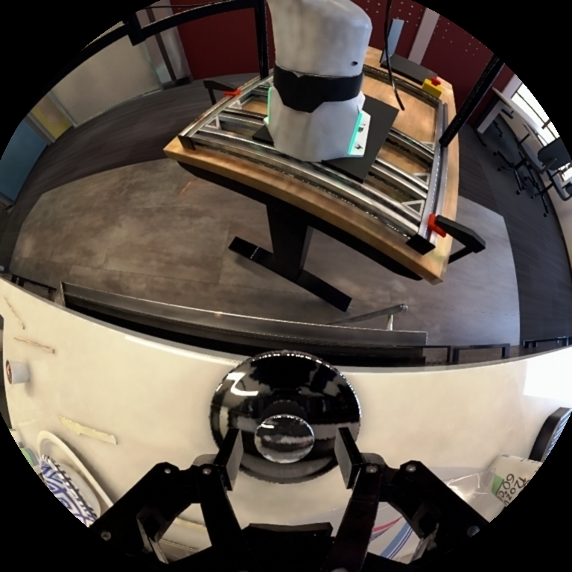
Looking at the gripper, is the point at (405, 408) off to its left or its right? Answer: right
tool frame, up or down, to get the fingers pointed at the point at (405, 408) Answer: down
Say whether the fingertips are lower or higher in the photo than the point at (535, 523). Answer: higher
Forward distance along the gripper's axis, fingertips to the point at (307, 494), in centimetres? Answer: 2.7
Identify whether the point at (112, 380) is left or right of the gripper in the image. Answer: left
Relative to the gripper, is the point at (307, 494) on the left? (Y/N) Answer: N
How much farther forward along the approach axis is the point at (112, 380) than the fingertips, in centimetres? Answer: 4.8
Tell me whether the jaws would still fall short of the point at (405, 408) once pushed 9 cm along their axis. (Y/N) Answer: N
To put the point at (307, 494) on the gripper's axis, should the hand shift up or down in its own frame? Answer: down
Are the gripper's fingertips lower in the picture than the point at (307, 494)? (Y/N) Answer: N
